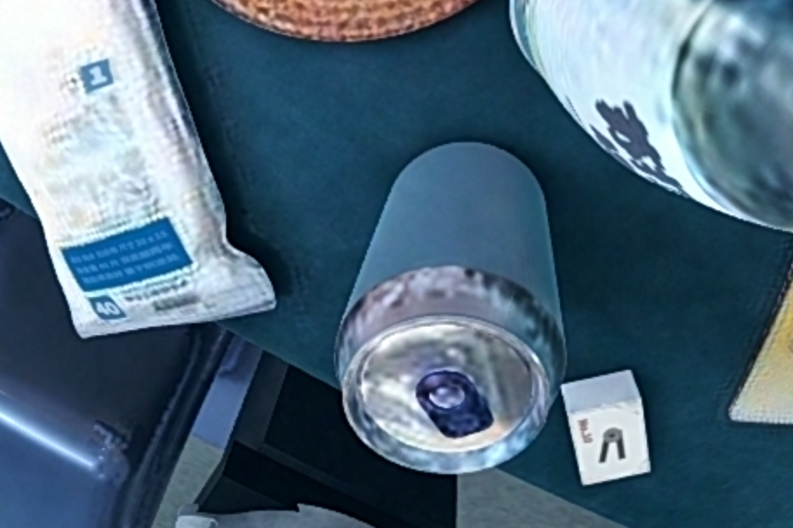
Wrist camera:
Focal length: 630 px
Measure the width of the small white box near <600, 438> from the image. Just about 0.037 m.
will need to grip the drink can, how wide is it Somewhere near 0.061 m.
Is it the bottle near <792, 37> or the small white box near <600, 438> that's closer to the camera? Pretty sure it's the bottle.
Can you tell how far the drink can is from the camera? 0.161 m.
